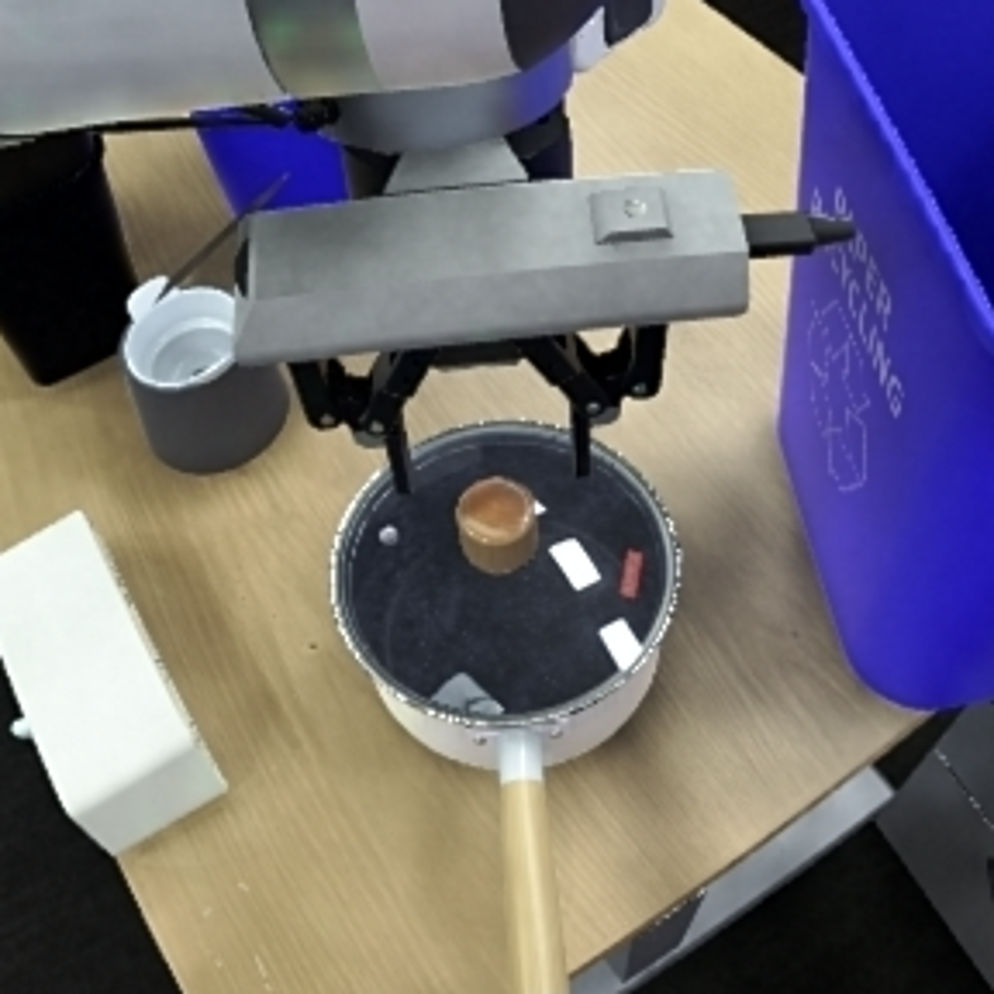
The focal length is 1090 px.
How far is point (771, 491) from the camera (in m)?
0.652
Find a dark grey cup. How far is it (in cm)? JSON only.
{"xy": [177, 422], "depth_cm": 60.4}
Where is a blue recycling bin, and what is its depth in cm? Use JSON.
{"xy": [947, 364], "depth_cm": 37.0}
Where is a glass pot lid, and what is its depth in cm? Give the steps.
Pixel: (557, 605)
Endpoints: (328, 574), (679, 574)
Size in the image = 679 − 328 = 351 px
Physical size ≈ 17.0 cm
Depth = focal length × physical size ÷ size in the image = 1090 × 17.0 ÷ 351 = 52.8 cm
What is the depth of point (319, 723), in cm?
55.6
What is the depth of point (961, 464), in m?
0.381
